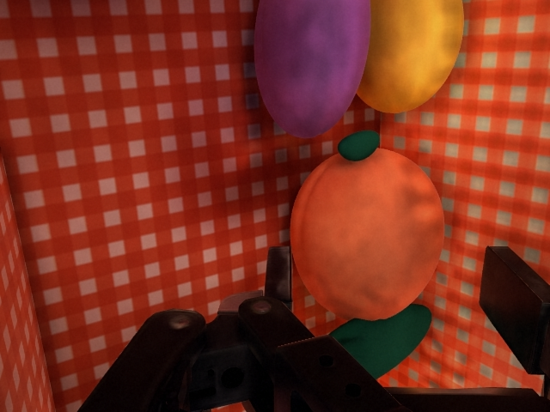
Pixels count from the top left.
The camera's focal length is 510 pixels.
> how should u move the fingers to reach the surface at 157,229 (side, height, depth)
76 mm left, 10 mm up and 8 mm forward from the fingertips.
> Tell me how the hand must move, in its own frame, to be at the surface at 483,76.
Looks like 35 mm right, 60 mm up and 24 mm forward.
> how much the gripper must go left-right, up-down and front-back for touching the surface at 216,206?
57 mm left, 14 mm up and 20 mm forward in the hand's frame.
